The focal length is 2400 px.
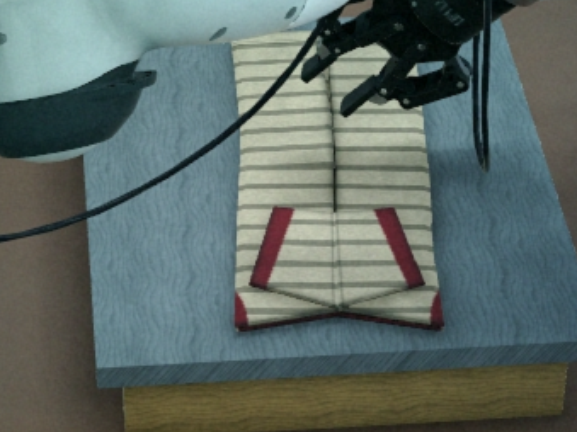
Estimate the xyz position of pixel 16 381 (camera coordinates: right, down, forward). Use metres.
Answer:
(-0.213, 0.130, 1.875)

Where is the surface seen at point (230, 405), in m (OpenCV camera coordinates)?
(-0.044, 0.143, 1.812)

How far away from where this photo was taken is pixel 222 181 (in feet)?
6.351

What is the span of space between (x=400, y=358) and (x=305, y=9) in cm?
34.9

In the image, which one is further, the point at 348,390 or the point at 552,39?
the point at 552,39

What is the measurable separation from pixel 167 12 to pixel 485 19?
1.021ft

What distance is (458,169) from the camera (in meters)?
1.953

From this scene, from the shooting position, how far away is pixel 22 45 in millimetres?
1487

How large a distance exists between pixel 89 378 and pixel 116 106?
1.372 ft

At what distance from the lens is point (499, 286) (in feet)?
6.011

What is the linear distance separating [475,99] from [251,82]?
21.8 centimetres

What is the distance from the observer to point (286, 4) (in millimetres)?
1510

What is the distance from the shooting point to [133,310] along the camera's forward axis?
1.803 m

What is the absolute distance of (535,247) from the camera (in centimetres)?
187.2

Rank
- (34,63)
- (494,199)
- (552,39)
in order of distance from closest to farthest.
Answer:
(34,63), (494,199), (552,39)

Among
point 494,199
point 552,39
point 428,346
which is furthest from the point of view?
point 552,39

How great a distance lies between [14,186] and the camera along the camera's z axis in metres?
2.080

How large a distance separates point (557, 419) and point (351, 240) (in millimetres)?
209

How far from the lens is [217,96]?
203.3cm

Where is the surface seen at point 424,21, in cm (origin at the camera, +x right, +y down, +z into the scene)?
(10.4, -14.9, 183.2)

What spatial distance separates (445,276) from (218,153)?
237mm

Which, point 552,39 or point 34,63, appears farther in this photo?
point 552,39

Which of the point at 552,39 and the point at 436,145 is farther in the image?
the point at 552,39
